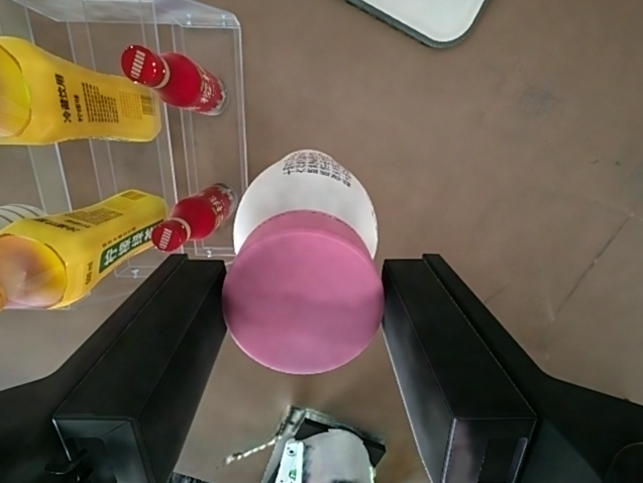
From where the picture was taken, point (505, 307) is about 53.4 centimetres away.
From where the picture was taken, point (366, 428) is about 61.0 centimetres away.
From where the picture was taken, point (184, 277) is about 7.0 centimetres away.
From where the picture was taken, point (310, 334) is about 7.4 centimetres away.
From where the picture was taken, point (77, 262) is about 22.1 centimetres away.
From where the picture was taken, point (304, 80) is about 40.7 centimetres away.
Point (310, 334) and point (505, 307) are 56.1 centimetres apart.
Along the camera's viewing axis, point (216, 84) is 34.8 centimetres out.
